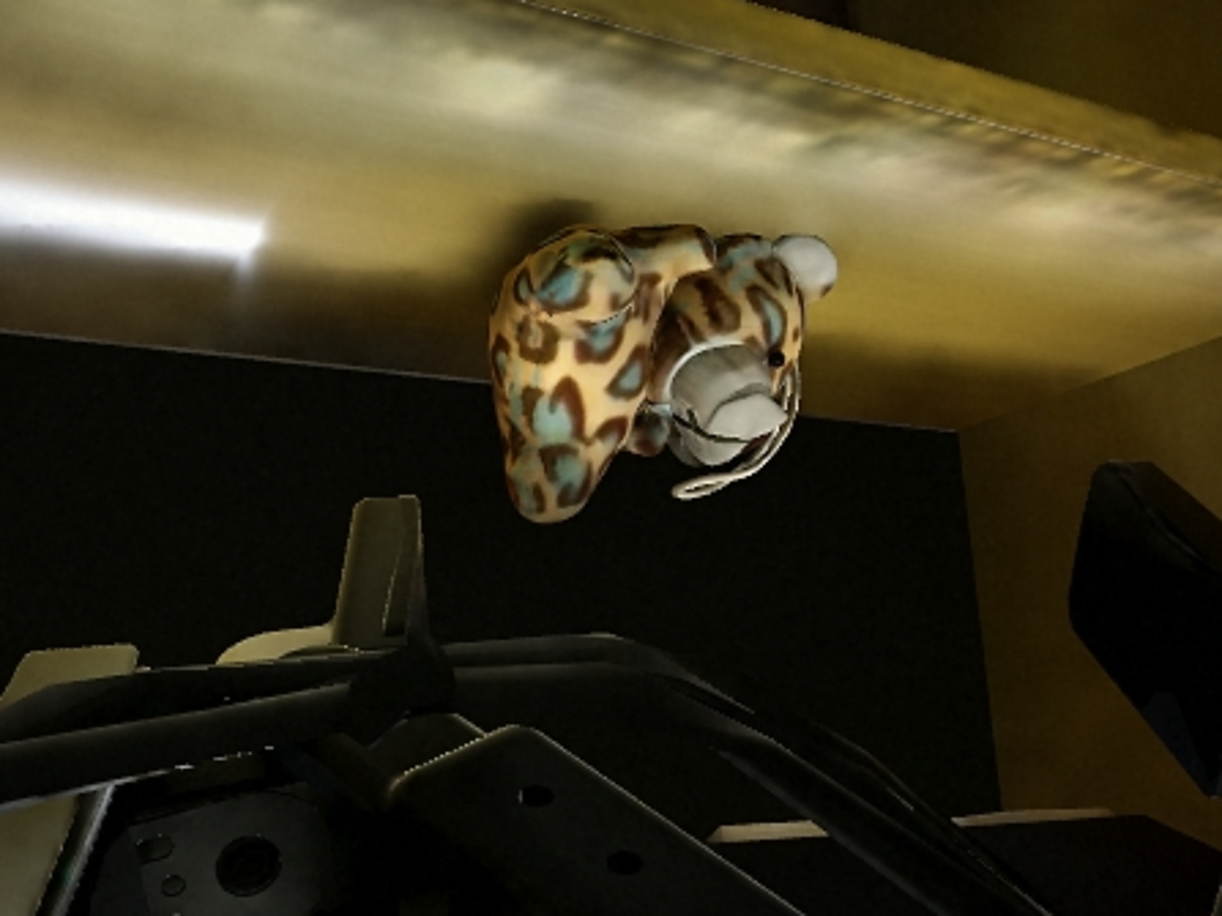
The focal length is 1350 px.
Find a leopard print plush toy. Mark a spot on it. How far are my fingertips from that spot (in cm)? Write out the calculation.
Where the fingertips would meet: at (739, 506), depth ≈ 16.9 cm
Leopard print plush toy: at (578, 397), depth ≈ 23.1 cm
Ahead = object depth - fingertip depth = 23.1 - 16.9 = 6.2 cm
Right of the fingertips ≈ -1.8 cm
Down from the fingertips ≈ -2.3 cm
Straight-line distance = √(ahead² + right² + down²) = √(6.2² + (-1.8)² + (-2.3)²) = 6.9 cm
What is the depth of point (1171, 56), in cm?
32.6
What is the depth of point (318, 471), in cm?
28.5
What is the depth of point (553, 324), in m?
0.223
